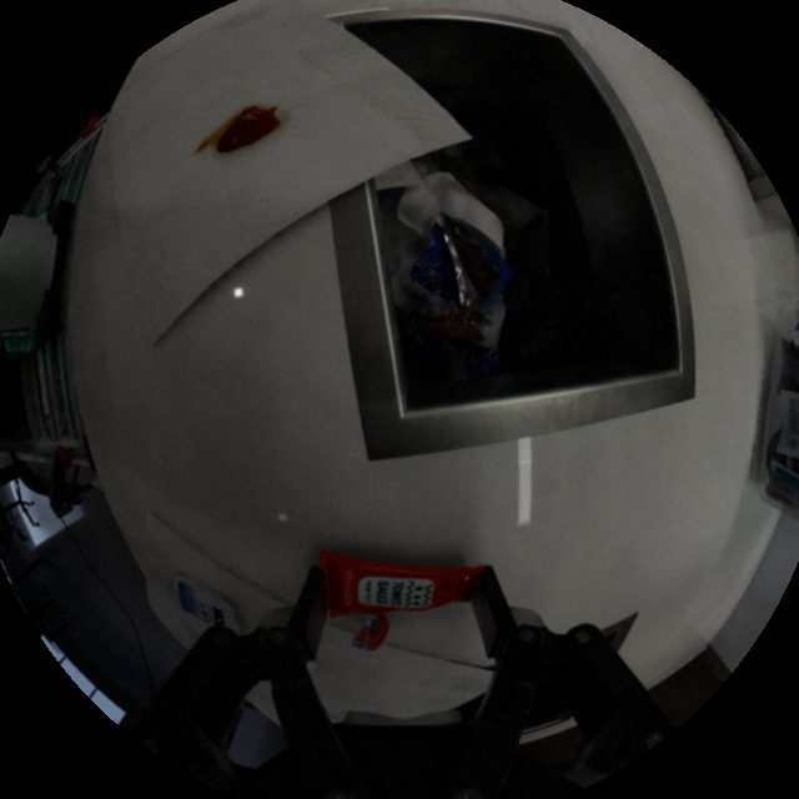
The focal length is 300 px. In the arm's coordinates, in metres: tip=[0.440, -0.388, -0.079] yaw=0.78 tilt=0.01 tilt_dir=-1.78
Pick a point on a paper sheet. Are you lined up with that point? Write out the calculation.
Paper sheet: pixel (221, 134)
Spot straight below the gripper: (401, 562)
Gap right in the picture ≈ -0.095 m
Gap up in the picture ≈ 0.222 m
Picture right, in the arm's axes = (cos(yaw), sin(yaw)) = (cos(0.78), sin(0.78)) = (0.711, 0.703)
Picture up, in the arm's axes = (-sin(yaw), cos(yaw)) = (-0.703, 0.711)
Move = gap right × picture right + gap up × picture up = -0.095 × (0.711, 0.703) + 0.222 × (-0.703, 0.711) = (-0.224, 0.091) m
Goal = tip + move = (0.440, -0.388) + (-0.224, 0.091) = (0.216, -0.297) m
Distance to move = √((-0.224)² + 0.091²) = 0.242 m
Lined up (within 0.02 m)? 0.242 ≥ 0.02, so no
